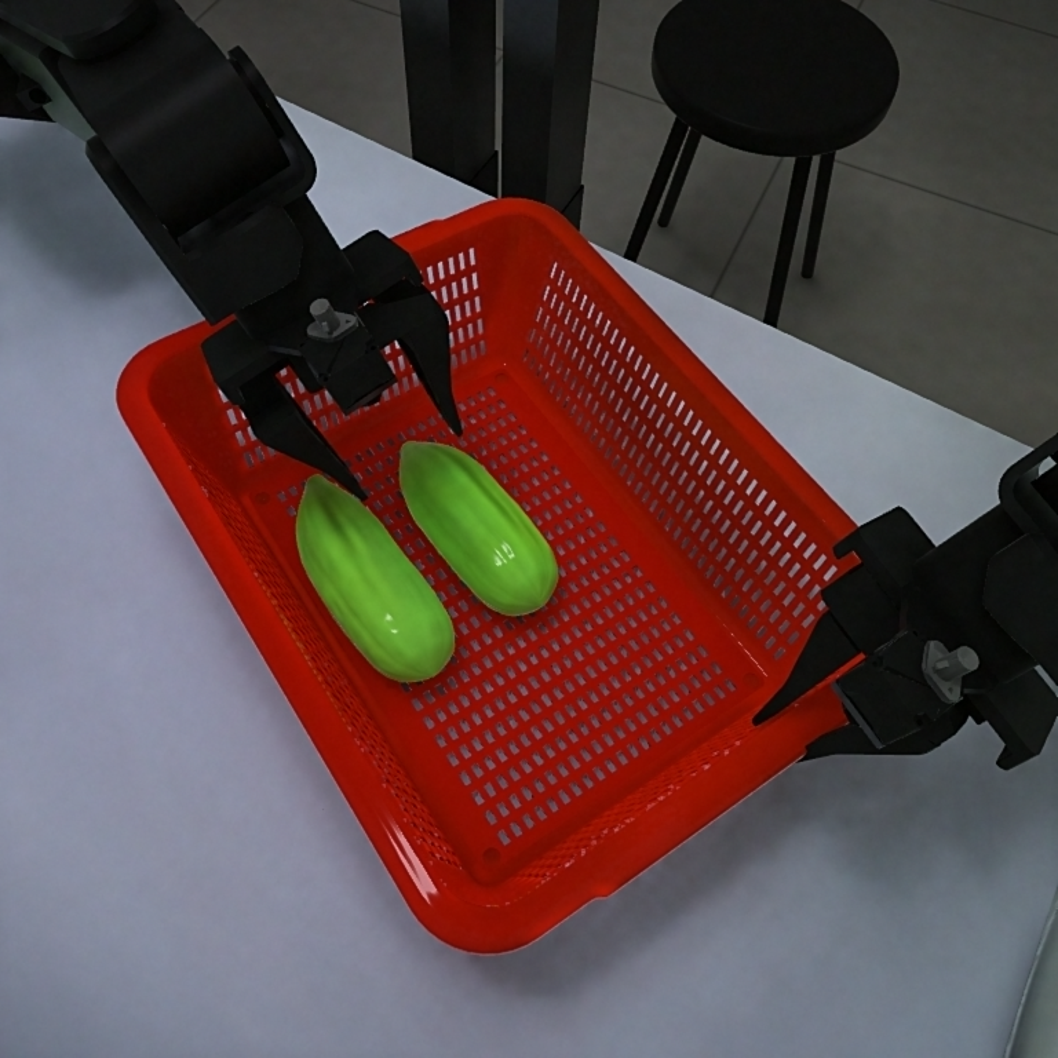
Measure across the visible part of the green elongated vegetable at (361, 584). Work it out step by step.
True size ≈ 4.9 cm
Endpoints: (328, 610), (403, 552)
Size in the image = √((403 - 328)² + (610 - 552)²) = 95 px
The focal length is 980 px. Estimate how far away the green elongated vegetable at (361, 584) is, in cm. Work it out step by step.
Depth = focal length × true size / size in the image = 980 × 4.9 / 95 = 50.5 cm
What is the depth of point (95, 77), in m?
0.396
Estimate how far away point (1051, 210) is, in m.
1.812
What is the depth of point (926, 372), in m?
1.608
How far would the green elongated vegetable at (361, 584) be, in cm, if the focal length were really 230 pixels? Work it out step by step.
Depth = focal length × true size / size in the image = 230 × 4.9 / 95 = 11.9 cm
